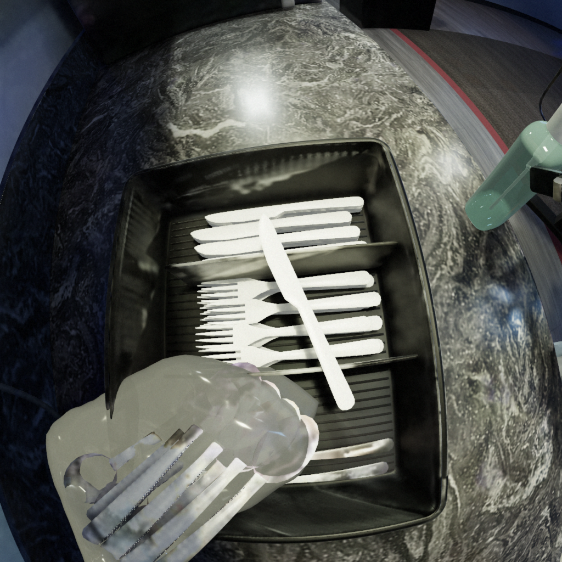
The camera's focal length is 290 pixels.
The real-world distance between the disposable fork at <246, 355> and the surface at <422, 372> is approximately 141 millimetres.
By my estimate, the disposable knife at <236, 216> is 272 millimetres from the camera.
Comparing the pump bottle at <504, 192> and the surface at <285, 91>, the more distant object is the surface at <285, 91>.
The z-distance from the camera to the disposable fork at <246, 355> is 236 millimetres.
The distance from the camera to the surface at <422, 426> is 170 millimetres.
Measured from the camera, the surface at <392, 111> is 324 millimetres away.
